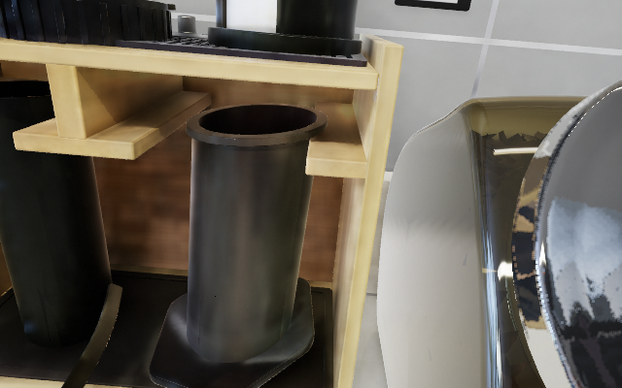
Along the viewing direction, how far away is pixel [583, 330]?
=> Pixel [583, 330] lies at roughly 9 cm from the camera.
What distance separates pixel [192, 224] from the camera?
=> The distance between the lens and pixel [192, 224] is 20 cm.
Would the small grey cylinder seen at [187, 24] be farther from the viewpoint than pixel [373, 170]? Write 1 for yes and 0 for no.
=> 1
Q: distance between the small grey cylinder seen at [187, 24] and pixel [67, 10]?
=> The straight-line distance between the small grey cylinder seen at [187, 24] and pixel [67, 10] is 8 cm.
